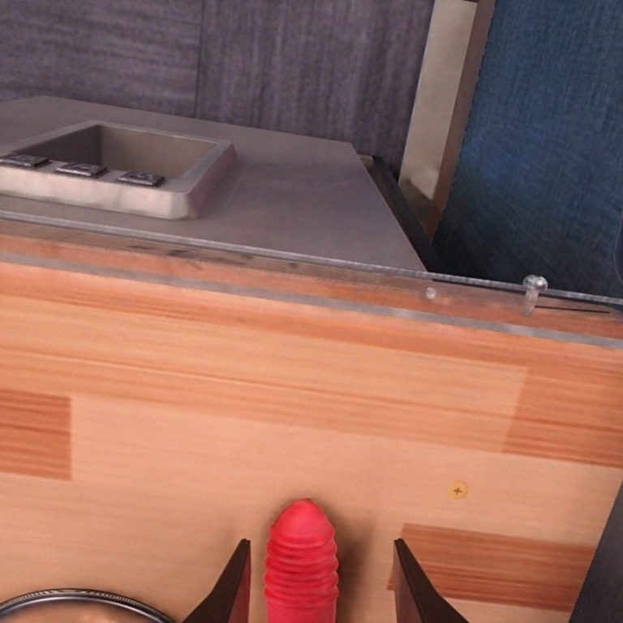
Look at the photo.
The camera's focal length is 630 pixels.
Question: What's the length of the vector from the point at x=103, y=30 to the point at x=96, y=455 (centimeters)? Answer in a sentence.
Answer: Going straight from the point at x=103, y=30 to the point at x=96, y=455 covers 57.2 cm.

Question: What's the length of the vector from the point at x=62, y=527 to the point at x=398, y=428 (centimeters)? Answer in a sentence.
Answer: Going straight from the point at x=62, y=527 to the point at x=398, y=428 covers 11.6 cm.

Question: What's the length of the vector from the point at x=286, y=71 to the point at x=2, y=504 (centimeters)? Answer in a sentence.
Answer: Going straight from the point at x=286, y=71 to the point at x=2, y=504 covers 55.3 cm.

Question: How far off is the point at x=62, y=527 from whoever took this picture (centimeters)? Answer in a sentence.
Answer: The depth at the point at x=62, y=527 is 20.8 cm.

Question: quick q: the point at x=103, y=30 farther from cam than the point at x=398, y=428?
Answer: yes

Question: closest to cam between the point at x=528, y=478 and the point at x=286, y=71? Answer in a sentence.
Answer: The nearer to the camera, of the point at x=528, y=478 and the point at x=286, y=71, is the point at x=528, y=478.

